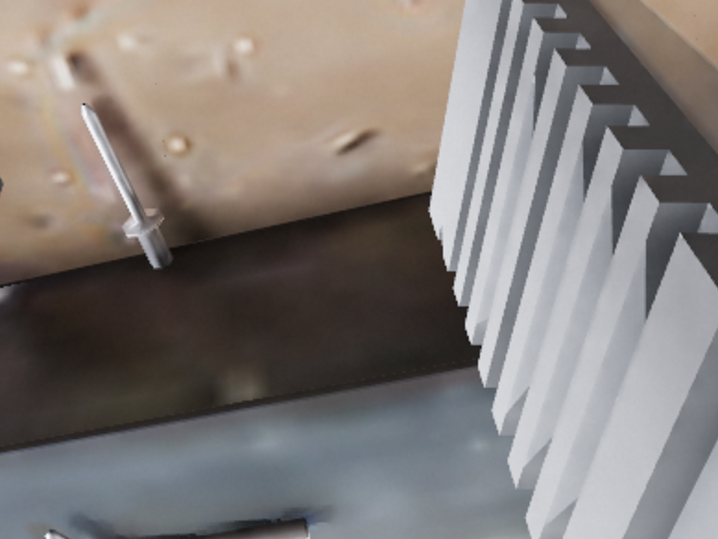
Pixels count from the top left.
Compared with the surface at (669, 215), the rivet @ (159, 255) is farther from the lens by 12.7 cm.
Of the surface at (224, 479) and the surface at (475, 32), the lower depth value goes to the surface at (475, 32).
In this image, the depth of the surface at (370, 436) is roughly 14.4 cm.
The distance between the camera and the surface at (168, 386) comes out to 14.3 cm.
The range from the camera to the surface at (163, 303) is 15.9 cm.
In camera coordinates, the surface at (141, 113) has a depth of 15.2 cm.
